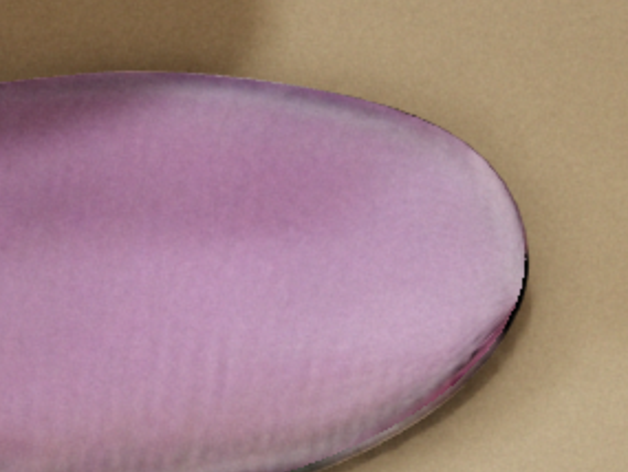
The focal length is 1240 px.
larger camera distance the point at (199, 466) or the point at (283, 142):
The point at (283, 142)
the point at (65, 338) z distance from camera:
0.18 meters
the pink insole at (239, 307) range from camera:
0.19 meters
